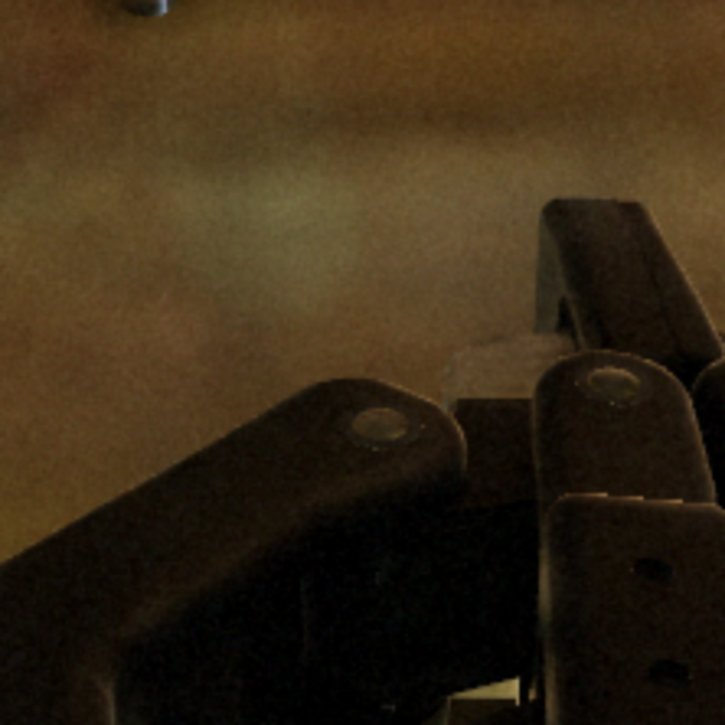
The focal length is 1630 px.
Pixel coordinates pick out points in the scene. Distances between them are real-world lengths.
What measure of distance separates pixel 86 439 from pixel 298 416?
0.082m

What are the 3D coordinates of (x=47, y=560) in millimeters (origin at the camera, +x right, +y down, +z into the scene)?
(-20, 12, 102)

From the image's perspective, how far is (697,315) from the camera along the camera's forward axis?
0.141 meters

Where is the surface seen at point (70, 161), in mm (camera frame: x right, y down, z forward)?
(-40, -27, 220)

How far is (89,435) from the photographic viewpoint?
0.643 ft

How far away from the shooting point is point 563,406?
12.1 cm

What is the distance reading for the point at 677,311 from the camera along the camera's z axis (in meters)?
0.142

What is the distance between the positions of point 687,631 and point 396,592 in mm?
31

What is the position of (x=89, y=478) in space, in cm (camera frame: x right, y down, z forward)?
(-3.2, 1.3, 19.3)

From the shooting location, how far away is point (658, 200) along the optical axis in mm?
221

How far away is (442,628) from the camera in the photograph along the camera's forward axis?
12.2cm

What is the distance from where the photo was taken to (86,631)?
3.80 inches

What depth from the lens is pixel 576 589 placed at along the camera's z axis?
3.70 inches

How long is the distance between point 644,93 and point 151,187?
0.072 metres

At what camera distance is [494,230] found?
217 millimetres
